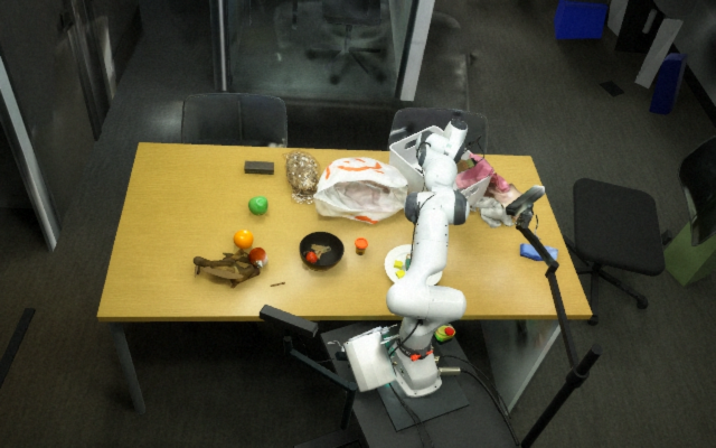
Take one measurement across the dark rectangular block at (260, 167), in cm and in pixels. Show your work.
Actual span ≈ 12.7 cm
Endpoints: (244, 166), (273, 168)
Span in pixels = √((273 - 244)² + (168 - 166)²) = 29 px
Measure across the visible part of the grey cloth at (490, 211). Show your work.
Actual span ≈ 16.7 cm
Endpoints: (478, 200), (507, 226)
Span in pixels = √((507 - 478)² + (226 - 200)²) = 39 px
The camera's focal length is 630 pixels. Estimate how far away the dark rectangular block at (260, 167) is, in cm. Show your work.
Distance = focal length × actual span / span in pixels = 630 × 12.7 / 29 = 275.9 cm
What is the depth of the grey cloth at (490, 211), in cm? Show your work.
Distance = focal length × actual span / span in pixels = 630 × 16.7 / 39 = 269.8 cm
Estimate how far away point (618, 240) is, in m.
3.194
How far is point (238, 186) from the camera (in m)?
2.668
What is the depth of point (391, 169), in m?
2.678
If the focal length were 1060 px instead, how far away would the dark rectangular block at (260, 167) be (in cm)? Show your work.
Distance = focal length × actual span / span in pixels = 1060 × 12.7 / 29 = 464.2 cm
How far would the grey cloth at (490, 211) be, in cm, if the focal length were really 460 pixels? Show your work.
Distance = focal length × actual span / span in pixels = 460 × 16.7 / 39 = 197.0 cm
